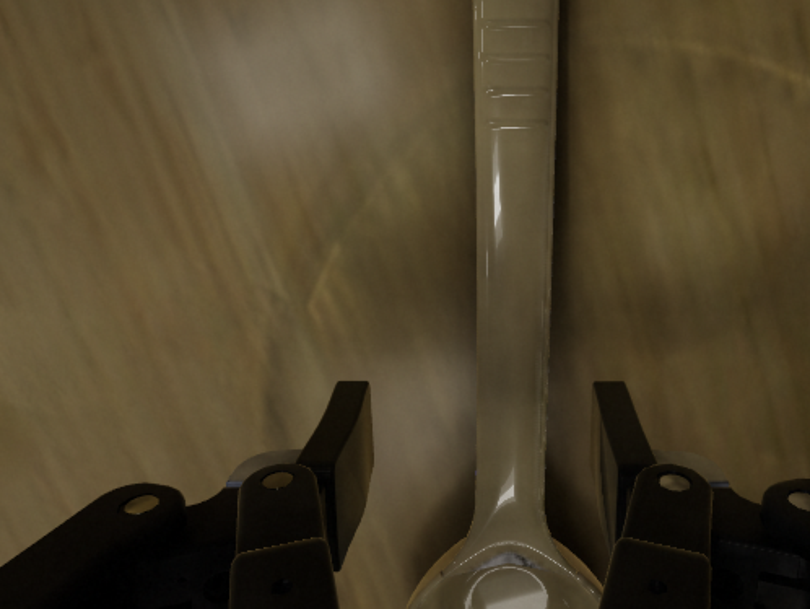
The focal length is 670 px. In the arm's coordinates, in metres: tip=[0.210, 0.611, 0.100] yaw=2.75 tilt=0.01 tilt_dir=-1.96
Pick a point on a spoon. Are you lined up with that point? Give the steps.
Spoon: pixel (513, 360)
Going straight down, the gripper lands at: (483, 381)
Gap right in the image ≈ 0.008 m
Gap up in the image ≈ 0.007 m
Image right, in the arm's axes = (cos(yaw), sin(yaw)) = (cos(2.75), sin(2.75)) = (-0.924, 0.382)
Image up, in the arm's axes = (-sin(yaw), cos(yaw)) = (-0.382, -0.924)
Move = gap right * image right + gap up * image up = 0.008 * (-0.924, 0.382) + 0.007 * (-0.382, -0.924) = (-0.010, -0.003) m
New position = tip + move = (0.210, 0.611) + (-0.010, -0.003) = (0.200, 0.608) m
Distance to move = sqrt((-0.010)^2 + (-0.003)^2) = 0.010 m
Lined up (within 0.02 m)? 0.010 < 0.02, so yes
